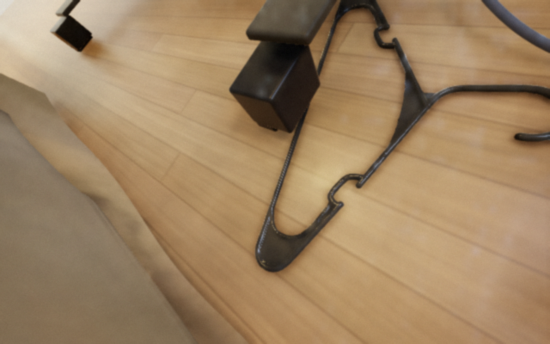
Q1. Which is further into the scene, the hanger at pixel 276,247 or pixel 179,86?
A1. pixel 179,86

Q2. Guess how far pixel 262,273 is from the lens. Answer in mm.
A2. 239

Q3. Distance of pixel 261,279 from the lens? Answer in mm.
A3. 237

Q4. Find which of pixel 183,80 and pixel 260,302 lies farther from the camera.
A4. pixel 183,80

